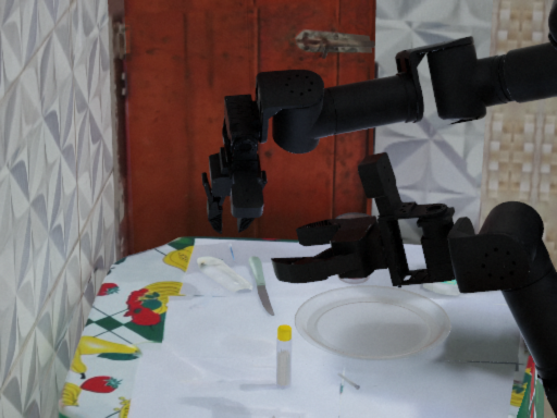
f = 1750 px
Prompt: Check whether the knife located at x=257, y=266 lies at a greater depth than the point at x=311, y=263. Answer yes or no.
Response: yes

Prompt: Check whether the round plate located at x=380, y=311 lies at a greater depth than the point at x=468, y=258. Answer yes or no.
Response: yes

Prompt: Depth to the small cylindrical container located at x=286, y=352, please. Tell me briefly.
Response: Maybe 249 centimetres.

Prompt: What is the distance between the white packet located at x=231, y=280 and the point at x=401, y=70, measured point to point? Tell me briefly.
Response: Estimated: 43 centimetres.

